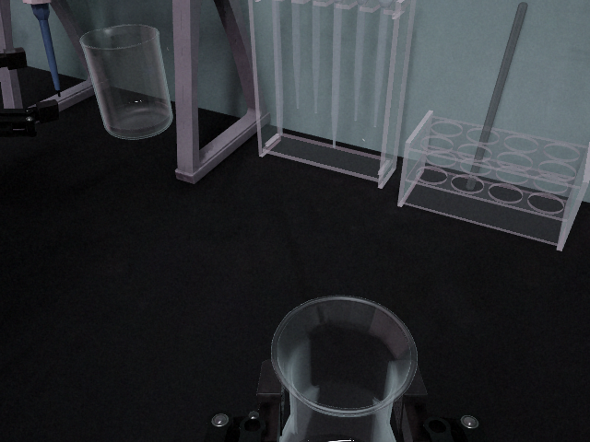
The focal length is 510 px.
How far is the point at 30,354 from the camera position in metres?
0.38

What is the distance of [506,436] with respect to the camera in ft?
1.05

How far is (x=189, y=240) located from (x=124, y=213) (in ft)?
0.28

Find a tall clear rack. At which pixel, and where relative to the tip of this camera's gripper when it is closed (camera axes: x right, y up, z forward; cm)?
(263, 63), offset (-5.0, 22.8, 36.7)

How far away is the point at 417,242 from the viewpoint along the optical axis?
18.60 inches

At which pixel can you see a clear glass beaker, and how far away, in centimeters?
(111,52), 56.3 centimeters

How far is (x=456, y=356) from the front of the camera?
0.37 metres

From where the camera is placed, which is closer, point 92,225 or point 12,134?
point 12,134

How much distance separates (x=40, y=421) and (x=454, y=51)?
0.48 meters

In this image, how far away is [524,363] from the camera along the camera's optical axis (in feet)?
1.20

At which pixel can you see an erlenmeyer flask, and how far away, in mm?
[336, 390], 206 mm

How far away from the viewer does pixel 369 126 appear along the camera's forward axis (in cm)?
59.9

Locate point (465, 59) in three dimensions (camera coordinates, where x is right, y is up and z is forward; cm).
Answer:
(16.9, 16.1, 50.2)

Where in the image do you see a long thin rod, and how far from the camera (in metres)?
(487, 133), 0.493 metres

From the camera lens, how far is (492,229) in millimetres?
485

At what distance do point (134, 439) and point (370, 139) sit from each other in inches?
16.47

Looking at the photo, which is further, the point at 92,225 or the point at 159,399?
the point at 92,225

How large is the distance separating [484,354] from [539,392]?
43 mm

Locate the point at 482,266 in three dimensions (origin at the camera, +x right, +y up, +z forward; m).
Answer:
(0.165, -0.040, 0.445)

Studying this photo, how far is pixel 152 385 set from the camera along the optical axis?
1.166ft

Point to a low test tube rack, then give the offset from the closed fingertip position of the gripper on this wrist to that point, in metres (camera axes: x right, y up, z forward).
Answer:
[527, 219], offset (0.208, 0.059, 0.309)

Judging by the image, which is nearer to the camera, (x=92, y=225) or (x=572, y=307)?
(x=572, y=307)
